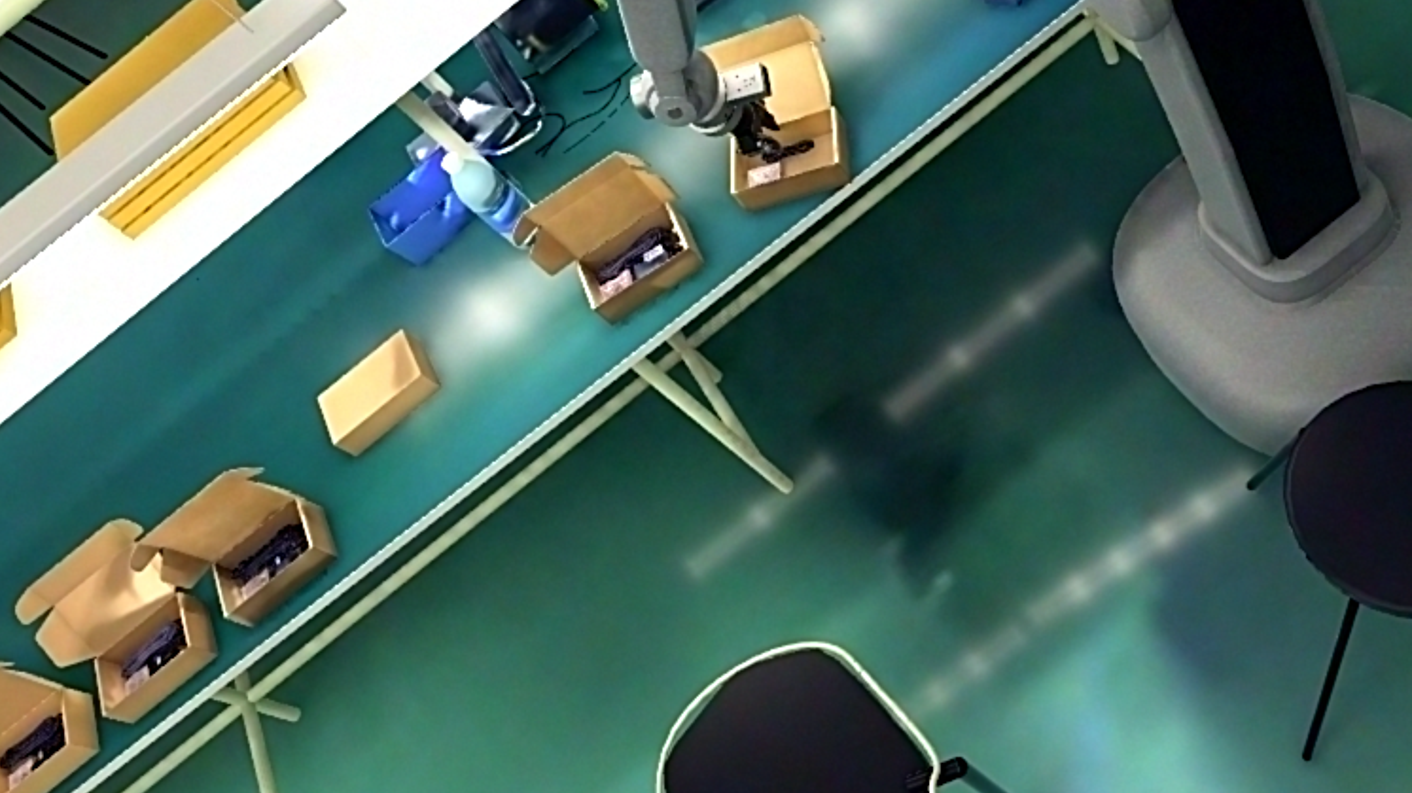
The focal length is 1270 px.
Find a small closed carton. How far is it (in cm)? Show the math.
Location: (411, 375)
Edges: (329, 433), (426, 354)
Apparent span = √((426 - 329)² + (433 - 354)²) = 125 px
Real span ≈ 18.5 cm
Depth = focal length · real span / apparent span = 1270 · 18.5 / 125 = 188.0 cm
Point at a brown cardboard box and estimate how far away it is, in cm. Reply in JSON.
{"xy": [19, 703], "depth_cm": 189.4}
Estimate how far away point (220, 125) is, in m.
1.82
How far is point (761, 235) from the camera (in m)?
1.84
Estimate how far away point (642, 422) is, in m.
2.70
